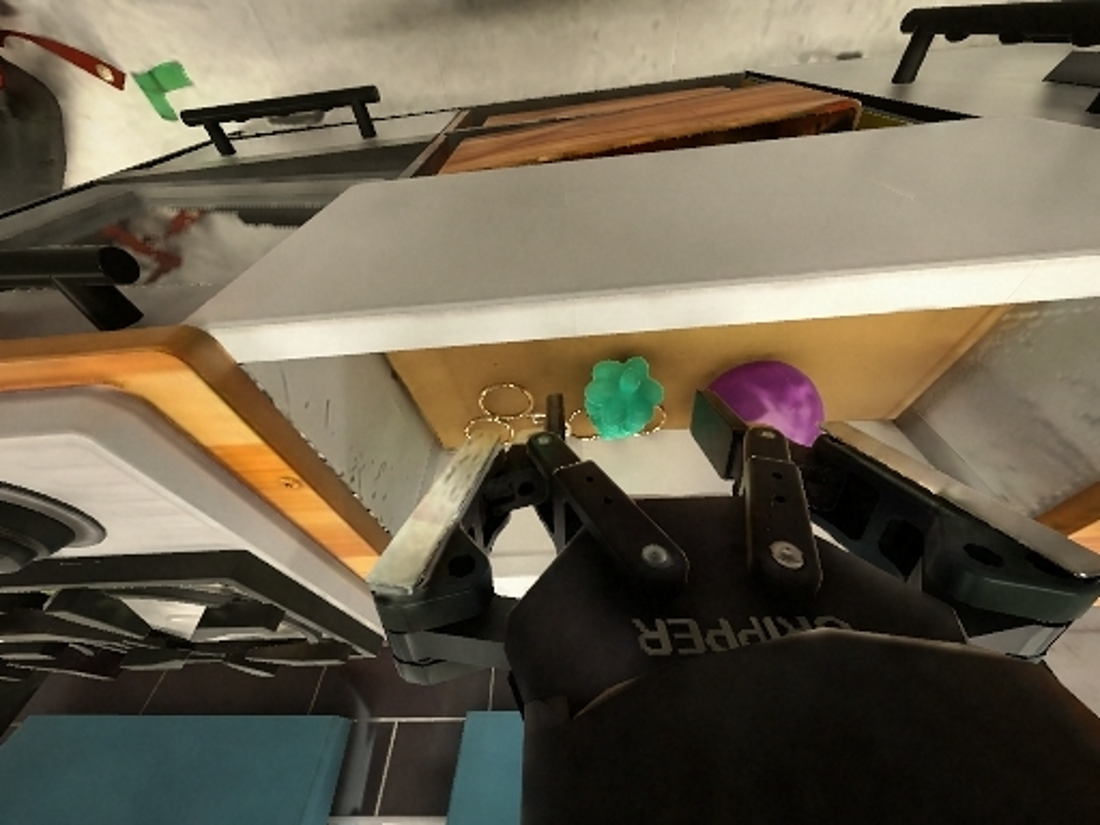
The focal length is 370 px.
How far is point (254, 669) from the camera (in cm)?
22.2
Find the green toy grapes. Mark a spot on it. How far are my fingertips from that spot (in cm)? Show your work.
Where the fingertips would meet: pixel (628, 404), depth ≈ 16.9 cm
Green toy grapes: pixel (619, 385), depth ≈ 19.1 cm
Ahead = object depth − fingertip depth = 19.1 − 16.9 = 2.2 cm
Right of the fingertips ≈ 0.1 cm
Down from the fingertips ≈ -1.0 cm
Distance = √(ahead² + right² + down²) = √(2.2² + 0.1² + (-1.0)²) = 2.4 cm
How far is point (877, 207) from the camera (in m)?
0.12
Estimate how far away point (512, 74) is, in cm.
48.5
